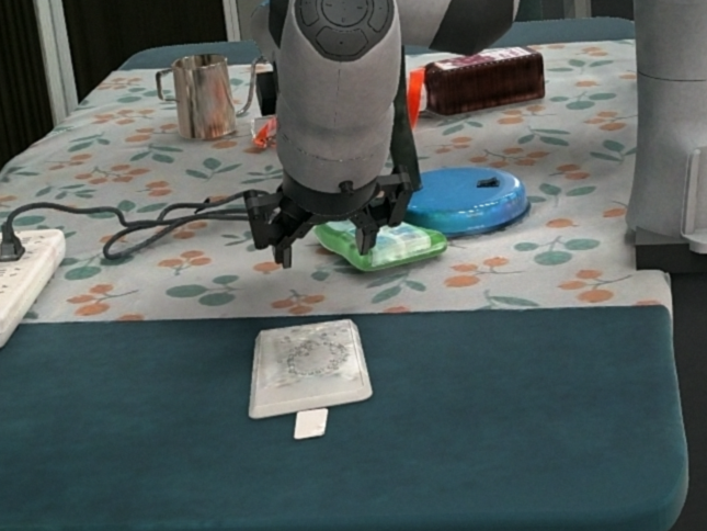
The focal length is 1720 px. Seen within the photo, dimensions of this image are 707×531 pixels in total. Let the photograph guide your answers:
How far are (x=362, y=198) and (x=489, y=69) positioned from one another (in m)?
0.678

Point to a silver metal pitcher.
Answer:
(204, 97)

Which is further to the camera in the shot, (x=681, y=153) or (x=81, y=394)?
(x=681, y=153)

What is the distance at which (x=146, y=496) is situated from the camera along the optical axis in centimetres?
119.5

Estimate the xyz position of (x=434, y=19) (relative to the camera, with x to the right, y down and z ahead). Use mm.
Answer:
(59, -179, 1256)

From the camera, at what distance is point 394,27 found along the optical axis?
1183 millimetres

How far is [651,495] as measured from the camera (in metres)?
1.127

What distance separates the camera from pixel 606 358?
4.376ft

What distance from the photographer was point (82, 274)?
162.4 cm

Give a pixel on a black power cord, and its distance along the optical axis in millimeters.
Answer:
[184, 219], 1691 millimeters

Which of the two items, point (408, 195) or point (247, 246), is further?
point (247, 246)

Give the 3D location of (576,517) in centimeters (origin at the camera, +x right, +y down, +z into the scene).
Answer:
(14.3, 16.2, 111.4)

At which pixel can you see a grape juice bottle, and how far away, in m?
(490, 86), 1.993 m

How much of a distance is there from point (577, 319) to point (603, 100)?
64.4 centimetres

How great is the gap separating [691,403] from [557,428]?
0.351 metres

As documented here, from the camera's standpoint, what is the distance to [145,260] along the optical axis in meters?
1.644

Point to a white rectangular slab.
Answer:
[338,375]

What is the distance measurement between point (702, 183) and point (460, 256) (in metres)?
0.231

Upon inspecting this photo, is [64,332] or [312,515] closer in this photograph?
[312,515]

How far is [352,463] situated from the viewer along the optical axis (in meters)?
1.211

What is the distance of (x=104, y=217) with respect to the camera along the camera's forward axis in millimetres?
1778
